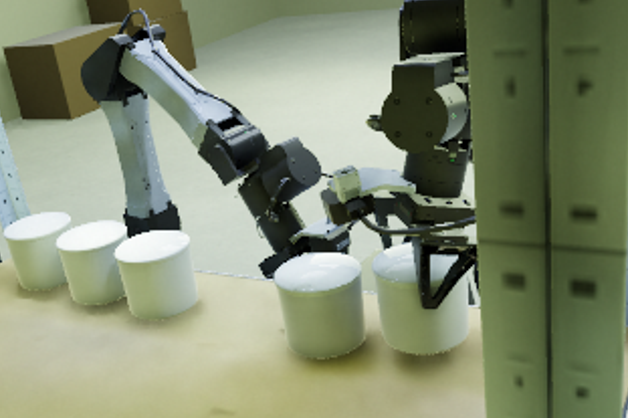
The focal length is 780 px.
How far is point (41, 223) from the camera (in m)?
1.071
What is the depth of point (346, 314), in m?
0.798
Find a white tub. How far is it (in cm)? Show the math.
Pixel: (309, 324)
Opposite edges: (284, 326), (365, 314)
Size in pixels = √((365 − 284)² + (326 − 314)²) = 82 px
Real size ≈ 8.5 cm
Depth = focal length × real size / size in pixels = 780 × 8.5 / 82 = 80.9 cm
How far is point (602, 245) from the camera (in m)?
0.358
